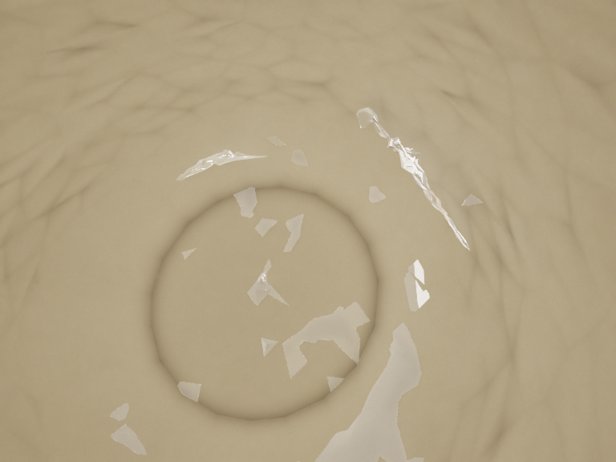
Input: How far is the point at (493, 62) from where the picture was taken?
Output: Approximately 7.3 centimetres
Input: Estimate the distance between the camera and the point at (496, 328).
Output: Approximately 8.1 centimetres
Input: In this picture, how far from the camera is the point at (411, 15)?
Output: Approximately 8.5 centimetres
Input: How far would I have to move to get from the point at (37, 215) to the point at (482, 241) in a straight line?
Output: Approximately 19.7 centimetres
